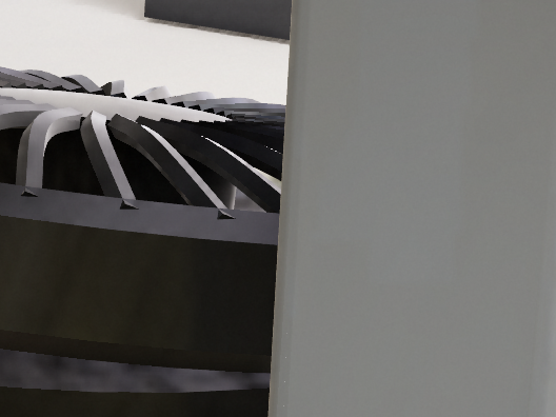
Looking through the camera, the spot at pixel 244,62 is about 41 inches away.
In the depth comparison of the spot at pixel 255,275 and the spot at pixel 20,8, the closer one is the spot at pixel 255,275.
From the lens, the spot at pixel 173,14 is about 45 inches away.
